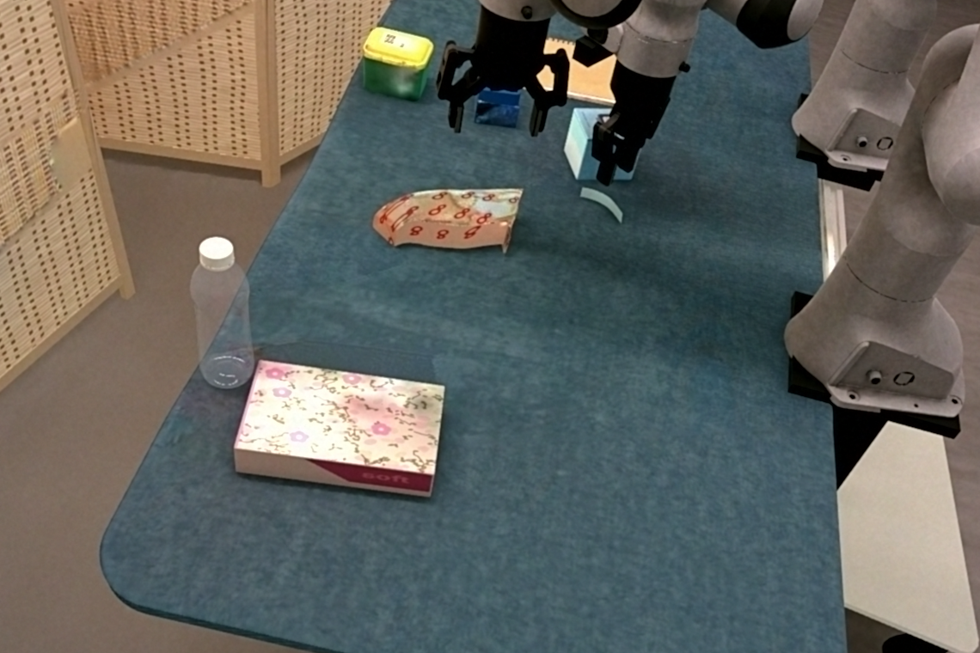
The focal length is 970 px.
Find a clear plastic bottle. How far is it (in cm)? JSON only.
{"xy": [229, 352], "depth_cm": 97.6}
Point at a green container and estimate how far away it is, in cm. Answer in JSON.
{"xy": [410, 77], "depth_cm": 137.9}
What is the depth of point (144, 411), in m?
1.890
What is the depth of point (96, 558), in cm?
167.6
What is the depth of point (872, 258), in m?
1.045
